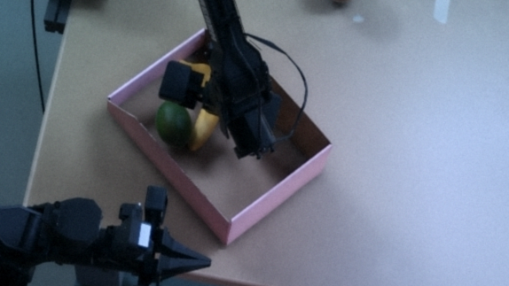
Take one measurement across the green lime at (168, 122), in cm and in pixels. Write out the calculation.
Physical size ≈ 6.3 cm
Opposite edges: (155, 118), (192, 131)
Size in the image = √((192 − 155)² + (131 − 118)²) = 39 px
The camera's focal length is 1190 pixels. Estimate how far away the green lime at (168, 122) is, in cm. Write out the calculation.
Distance from the camera = focal length × physical size ÷ size in the image = 1190 × 6.3 ÷ 39 = 192.2 cm
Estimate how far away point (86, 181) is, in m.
1.923
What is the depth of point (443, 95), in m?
2.019
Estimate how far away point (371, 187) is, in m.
1.953
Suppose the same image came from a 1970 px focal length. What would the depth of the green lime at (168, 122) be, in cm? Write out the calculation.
Distance from the camera = focal length × physical size ÷ size in the image = 1970 × 6.3 ÷ 39 = 318.2 cm
